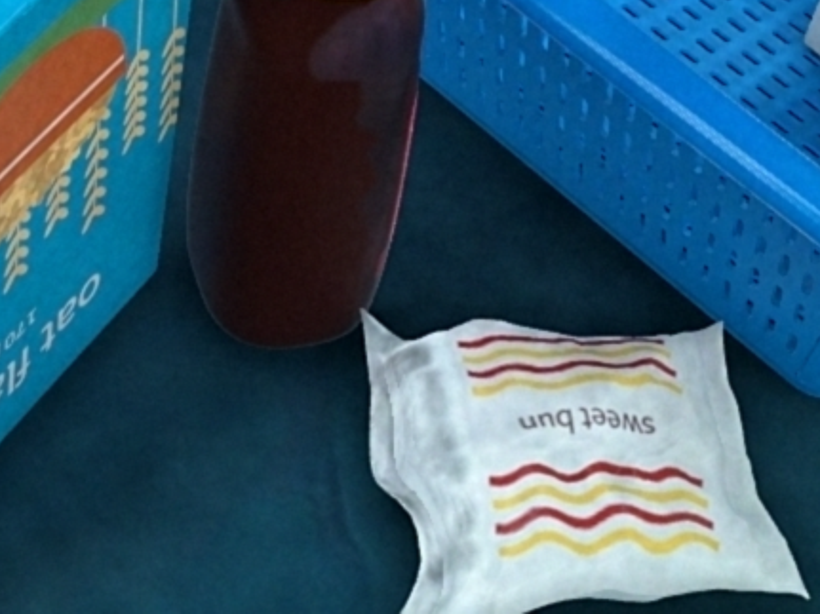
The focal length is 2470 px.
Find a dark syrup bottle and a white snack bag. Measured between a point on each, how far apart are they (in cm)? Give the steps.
Dark syrup bottle: at (267, 147), depth ~ 61.0 cm
White snack bag: at (484, 422), depth ~ 62.4 cm
Gap across the image ~ 8.9 cm
Depth gap = 62.4 - 61.0 = 1.4 cm
Total distance = sqrt(gap across the image**2 + depth gap**2) = sqrt(8.9**2 + 1.4**2) = 9.0 cm
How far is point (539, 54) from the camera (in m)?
0.666
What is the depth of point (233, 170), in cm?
62.6
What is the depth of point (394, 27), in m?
0.592
